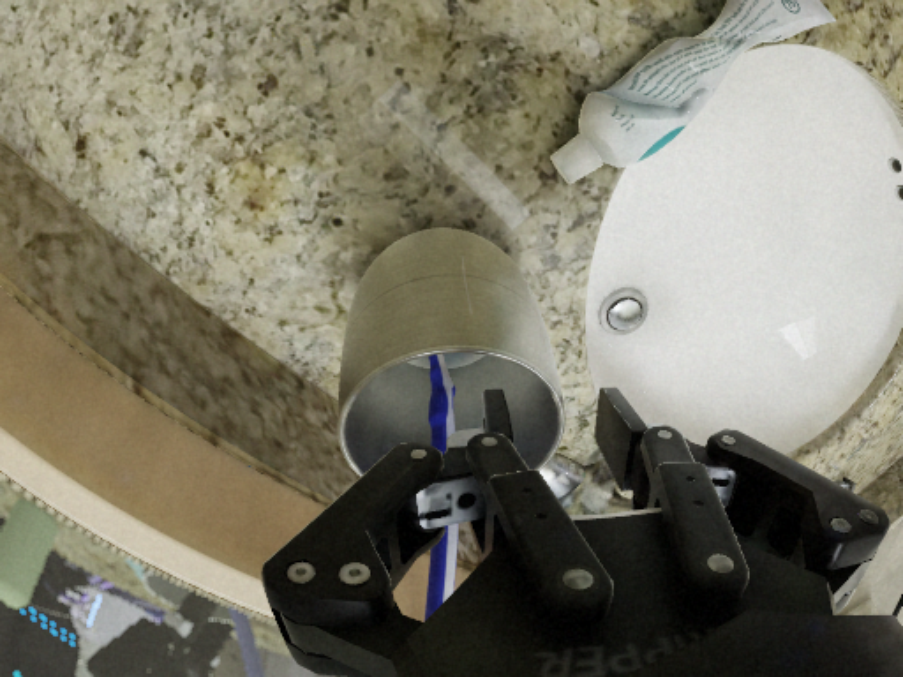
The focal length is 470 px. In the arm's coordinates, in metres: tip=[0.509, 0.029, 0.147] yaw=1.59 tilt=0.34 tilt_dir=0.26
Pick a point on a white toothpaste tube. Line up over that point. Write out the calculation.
White toothpaste tube: pixel (628, 133)
Going straight down, the gripper lands at: (516, 309)
Error right in the image ≈ 0.046 m
Error up in the image ≈ 0.086 m
Image right, in the arm's axes = (cos(yaw), sin(yaw)) = (cos(1.59), sin(1.59)) = (-0.019, 1.000)
Image up, in the arm's axes = (-sin(yaw), cos(yaw)) = (-1.000, -0.019)
Move = error right × image right + error up × image up = 0.046 × (-0.019, 1.000) + 0.086 × (-1.000, -0.019) = (-0.087, 0.044) m
Goal = tip + move = (0.509, 0.029) + (-0.087, 0.044) = (0.422, 0.073) m
Distance to move = √((-0.087)² + 0.044²) = 0.097 m
Lined up already (within 0.02 m)? 0.097 ≥ 0.02, so no
